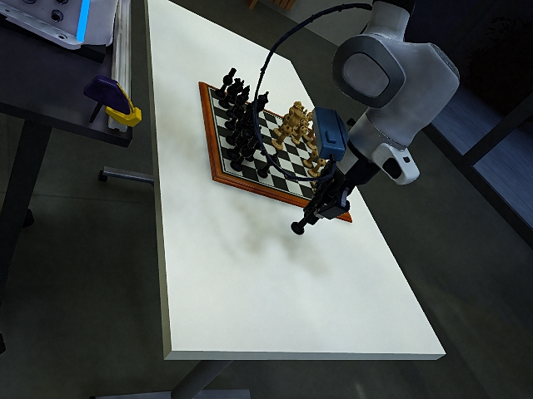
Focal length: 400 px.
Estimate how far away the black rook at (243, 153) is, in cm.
86.2
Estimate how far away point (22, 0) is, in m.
0.618
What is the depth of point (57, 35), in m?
0.645
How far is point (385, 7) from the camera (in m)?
0.650
